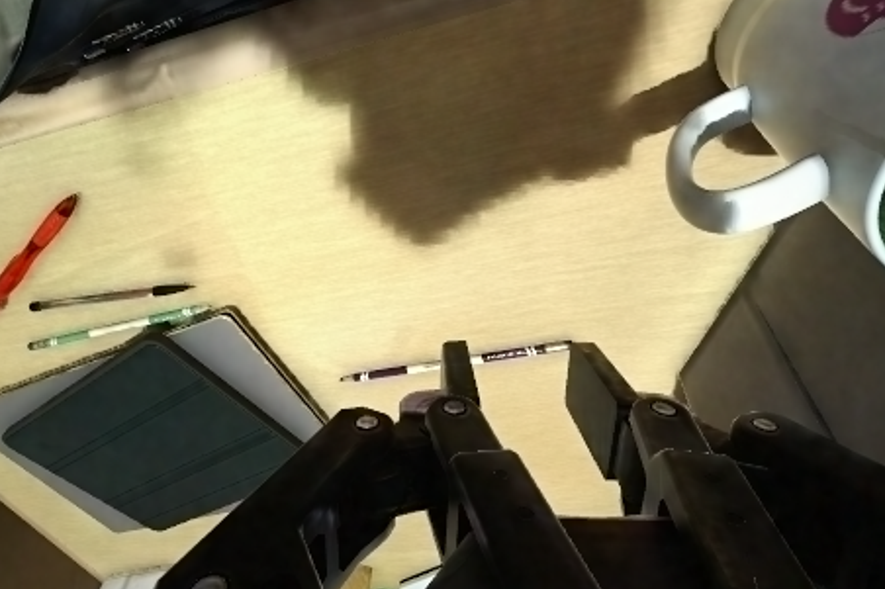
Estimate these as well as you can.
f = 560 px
How far off is the dark rectangular slab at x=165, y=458 from the fingertips in each gripper direction?
1) right by 0.252 m / down by 0.236 m / forward by 0.279 m
2) right by 0.252 m / up by 0.236 m / forward by 0.279 m
3) left by 0.252 m / down by 0.236 m / forward by 0.279 m
4) left by 0.252 m / up by 0.236 m / forward by 0.279 m
Answer: 3) left by 0.252 m / down by 0.236 m / forward by 0.279 m
Measure the sideways offset of the red pen at x=8, y=278 from the jaws.
1) right by 0.330 m
2) left by 0.330 m
Answer: 2) left by 0.330 m
Determine the lateral and vertical displacement of the end effector required to align it with the spot at pixel x=782, y=106 in the end effector's frame.
1) right by 0.107 m / up by 0.074 m
2) left by 0.107 m / up by 0.074 m
3) right by 0.107 m / down by 0.074 m
4) left by 0.107 m / down by 0.074 m
Answer: 1) right by 0.107 m / up by 0.074 m
How would the gripper need to translate, in its own coordinates, for its tips to touch the spot at pixel x=776, y=42?
1) left by 0.110 m / down by 0.098 m / forward by 0.092 m
2) left by 0.110 m / up by 0.098 m / forward by 0.092 m
3) right by 0.110 m / up by 0.098 m / forward by 0.092 m
4) right by 0.110 m / down by 0.098 m / forward by 0.092 m
Answer: 3) right by 0.110 m / up by 0.098 m / forward by 0.092 m
Is the silver laptop at x=226, y=355 to your left, gripper-wise?
1) Yes
2) No
Answer: 1) Yes
